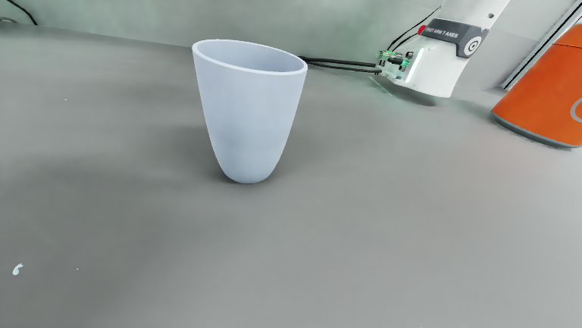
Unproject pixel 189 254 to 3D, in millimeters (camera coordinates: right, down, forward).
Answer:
(-69, 61, 126)

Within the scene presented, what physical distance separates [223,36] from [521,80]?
75.4 cm

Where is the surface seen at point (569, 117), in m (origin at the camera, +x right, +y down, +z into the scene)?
(0.570, -0.095, 0.384)

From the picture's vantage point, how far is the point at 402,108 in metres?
0.437

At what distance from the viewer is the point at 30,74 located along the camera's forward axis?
25.8cm

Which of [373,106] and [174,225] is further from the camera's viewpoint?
[373,106]

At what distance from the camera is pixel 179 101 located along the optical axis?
277mm

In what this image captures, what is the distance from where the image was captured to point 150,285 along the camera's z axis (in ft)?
0.363

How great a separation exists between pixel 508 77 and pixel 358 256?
124.2 centimetres

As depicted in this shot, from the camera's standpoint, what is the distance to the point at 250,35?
524 millimetres

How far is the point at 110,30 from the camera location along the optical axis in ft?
1.492

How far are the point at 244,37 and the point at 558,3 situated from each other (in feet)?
3.640

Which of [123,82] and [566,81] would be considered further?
[566,81]

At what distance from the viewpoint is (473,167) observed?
0.948 feet

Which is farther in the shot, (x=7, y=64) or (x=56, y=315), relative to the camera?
(x=7, y=64)

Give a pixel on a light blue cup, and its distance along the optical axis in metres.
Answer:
(249, 93), 0.111 metres

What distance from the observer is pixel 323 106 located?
0.361 meters

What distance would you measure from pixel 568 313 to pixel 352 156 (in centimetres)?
21.0
